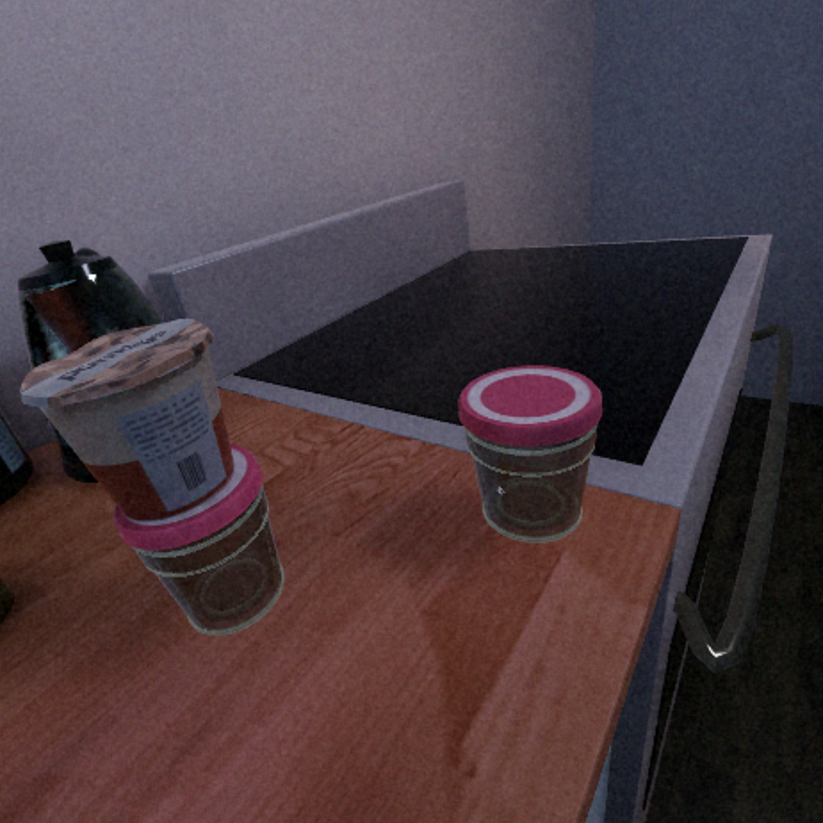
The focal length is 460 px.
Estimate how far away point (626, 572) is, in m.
0.26
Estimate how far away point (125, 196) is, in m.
0.60
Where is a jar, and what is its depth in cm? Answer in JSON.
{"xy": [551, 451], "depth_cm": 25.0}
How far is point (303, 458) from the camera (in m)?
0.43
